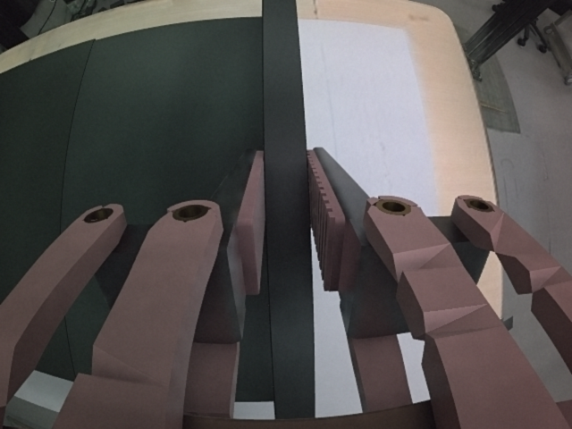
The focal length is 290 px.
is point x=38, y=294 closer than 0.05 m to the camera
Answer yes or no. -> Yes
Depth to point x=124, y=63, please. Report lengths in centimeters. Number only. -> 13.1
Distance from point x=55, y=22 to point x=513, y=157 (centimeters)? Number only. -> 246.1
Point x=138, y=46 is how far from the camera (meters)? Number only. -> 0.133
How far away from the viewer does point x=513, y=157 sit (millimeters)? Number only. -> 1035
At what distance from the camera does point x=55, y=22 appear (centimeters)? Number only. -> 96.0
